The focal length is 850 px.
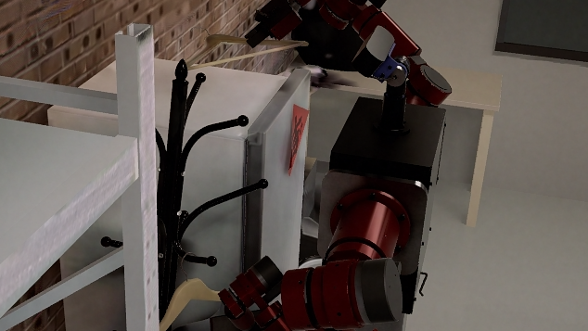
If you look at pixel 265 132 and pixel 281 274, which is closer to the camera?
pixel 281 274

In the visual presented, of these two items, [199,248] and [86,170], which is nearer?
[86,170]

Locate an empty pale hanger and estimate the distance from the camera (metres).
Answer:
[208, 46], 2.288 metres

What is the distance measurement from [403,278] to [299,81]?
0.845 meters

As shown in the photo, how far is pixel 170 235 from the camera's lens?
182.0 cm

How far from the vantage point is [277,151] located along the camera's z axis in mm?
2136

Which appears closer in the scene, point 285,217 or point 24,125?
point 24,125

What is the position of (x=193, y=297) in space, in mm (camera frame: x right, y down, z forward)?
(-218, 286, 1847)

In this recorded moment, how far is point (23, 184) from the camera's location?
95.8 centimetres

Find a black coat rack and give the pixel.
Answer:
[172, 165]

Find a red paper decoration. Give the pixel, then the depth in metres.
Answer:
[299, 127], 2.333 metres

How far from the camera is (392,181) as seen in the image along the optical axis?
1475 mm

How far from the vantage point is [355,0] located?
2.034 metres

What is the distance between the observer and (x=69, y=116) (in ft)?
6.904

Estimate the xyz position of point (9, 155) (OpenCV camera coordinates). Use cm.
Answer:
(-34.1, -1.2, 102.0)

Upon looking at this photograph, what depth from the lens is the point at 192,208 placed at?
2128mm

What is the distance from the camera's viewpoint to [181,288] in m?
1.812

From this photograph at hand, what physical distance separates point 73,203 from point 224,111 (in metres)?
1.234

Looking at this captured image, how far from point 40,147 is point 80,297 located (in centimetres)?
139.0

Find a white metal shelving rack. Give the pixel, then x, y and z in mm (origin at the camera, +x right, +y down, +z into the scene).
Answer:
(32, 161), at (-309, -4, 1008)

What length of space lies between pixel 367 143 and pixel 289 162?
74.8 cm
